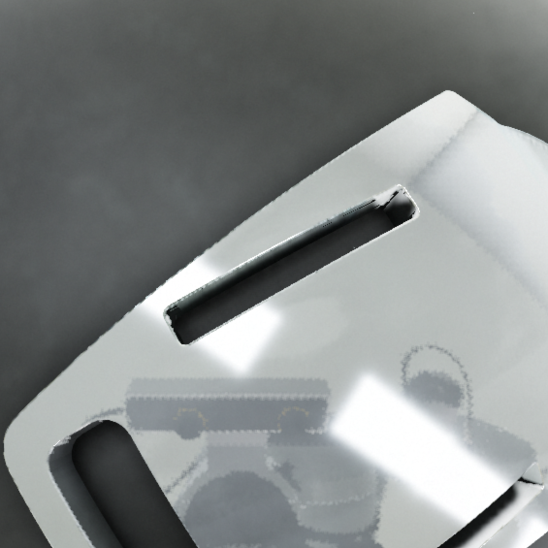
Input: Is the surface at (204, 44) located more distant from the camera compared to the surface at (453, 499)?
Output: Yes.
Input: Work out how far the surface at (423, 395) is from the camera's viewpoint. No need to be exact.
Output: 0.11 meters.
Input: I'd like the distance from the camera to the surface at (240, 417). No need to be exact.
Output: 0.10 meters.
